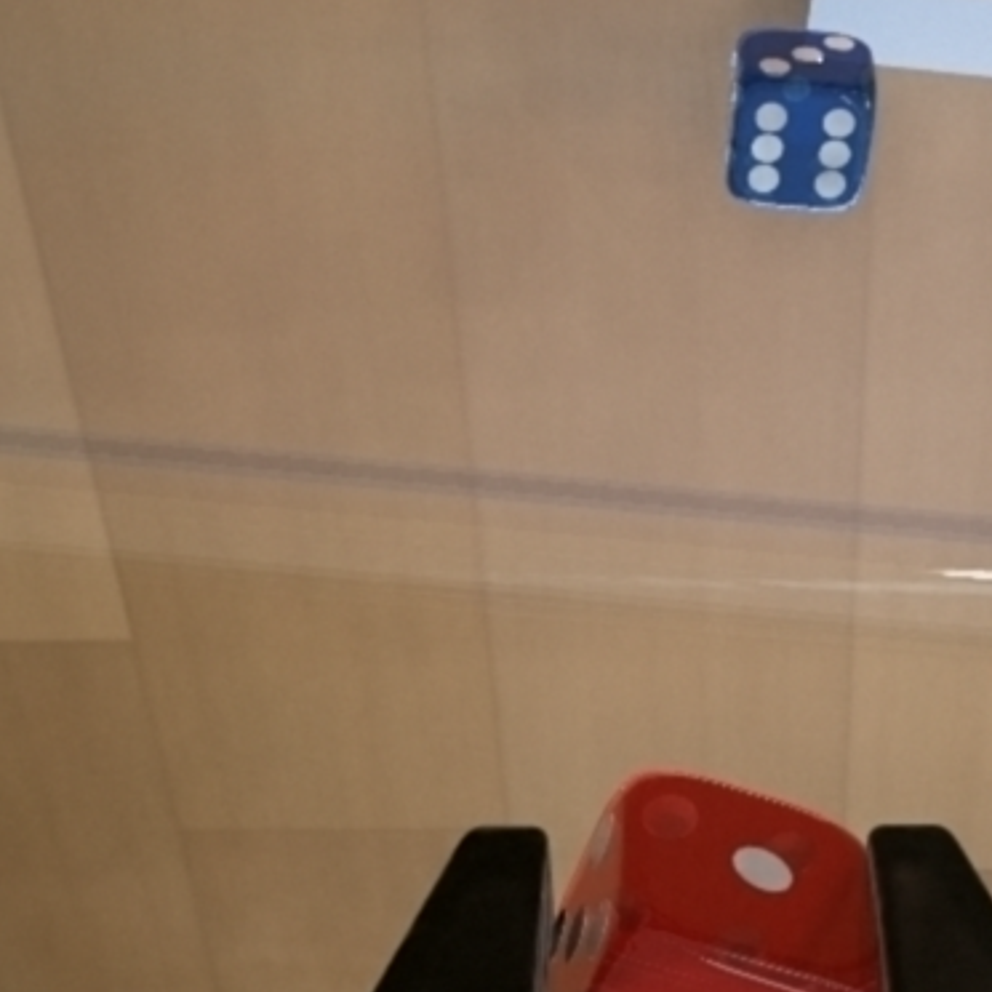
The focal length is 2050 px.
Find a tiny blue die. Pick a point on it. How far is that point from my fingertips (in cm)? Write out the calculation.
Where the fingertips would meet: pixel (706, 891), depth ≈ 10.7 cm
Tiny blue die: pixel (774, 86), depth ≈ 19.7 cm
Ahead = object depth - fingertip depth = 19.7 - 10.7 = 9.0 cm
Right of the fingertips ≈ 0.8 cm
Down from the fingertips ≈ -6.3 cm
Distance = sqrt(ahead^2 + right^2 + down^2) = sqrt(9.0^2 + 0.8^2 + (-6.3)^2) = 11.0 cm
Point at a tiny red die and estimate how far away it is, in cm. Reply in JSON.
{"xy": [732, 916], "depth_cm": 9.4}
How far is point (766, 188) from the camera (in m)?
0.203
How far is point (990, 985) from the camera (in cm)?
9.2
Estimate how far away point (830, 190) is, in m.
0.203
